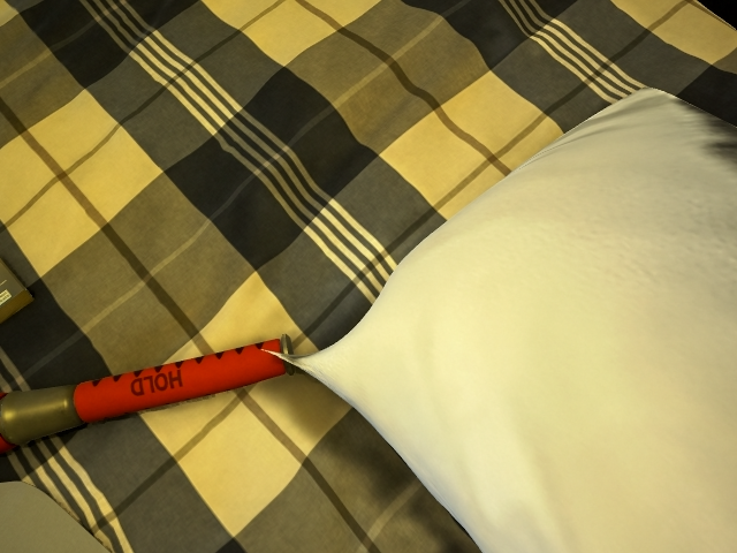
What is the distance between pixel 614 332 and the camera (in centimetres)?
37.5

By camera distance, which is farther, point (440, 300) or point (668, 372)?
point (440, 300)

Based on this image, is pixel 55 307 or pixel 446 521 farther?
pixel 55 307

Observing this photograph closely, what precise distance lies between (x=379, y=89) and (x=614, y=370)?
0.380 meters

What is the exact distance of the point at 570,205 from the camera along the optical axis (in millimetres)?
449

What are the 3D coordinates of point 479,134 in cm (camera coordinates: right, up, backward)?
(10.6, 13.6, -60.7)

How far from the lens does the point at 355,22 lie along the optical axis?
0.675 metres

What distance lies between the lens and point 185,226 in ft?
1.979

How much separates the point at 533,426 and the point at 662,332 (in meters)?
0.093

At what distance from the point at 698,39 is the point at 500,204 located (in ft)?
1.131

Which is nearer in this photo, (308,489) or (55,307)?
(308,489)

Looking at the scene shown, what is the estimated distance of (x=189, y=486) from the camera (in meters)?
0.503

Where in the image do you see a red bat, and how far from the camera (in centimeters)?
(225,375), 51.5 centimeters

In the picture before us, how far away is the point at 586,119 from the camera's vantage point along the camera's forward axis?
619 millimetres

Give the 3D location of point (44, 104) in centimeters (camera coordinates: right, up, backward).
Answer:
(-34.6, 18.4, -67.8)

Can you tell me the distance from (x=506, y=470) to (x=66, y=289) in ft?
1.411

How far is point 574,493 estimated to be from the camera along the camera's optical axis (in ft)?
1.212

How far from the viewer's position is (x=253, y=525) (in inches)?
19.21
